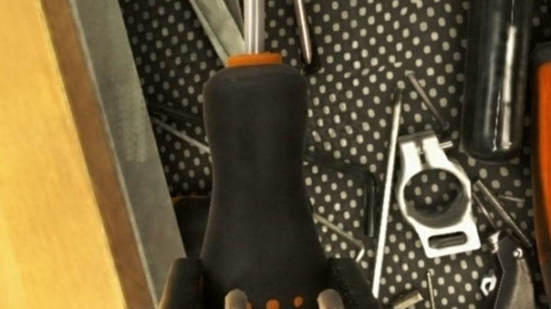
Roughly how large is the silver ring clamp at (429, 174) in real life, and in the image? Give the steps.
True size ≈ 5.4 cm
Endpoints: (421, 131), (445, 255)
Size in pixels = √((445 - 421)² + (255 - 131)²) = 126 px
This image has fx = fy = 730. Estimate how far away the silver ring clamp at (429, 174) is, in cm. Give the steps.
Distance from the camera = focal length × true size / size in pixels = 730 × 5.4 / 126 = 31.3 cm
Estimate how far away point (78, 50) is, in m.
0.23
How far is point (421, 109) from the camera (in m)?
0.31
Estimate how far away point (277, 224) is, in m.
0.15
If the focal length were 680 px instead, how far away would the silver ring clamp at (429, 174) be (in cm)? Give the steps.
Distance from the camera = focal length × true size / size in pixels = 680 × 5.4 / 126 = 29.1 cm
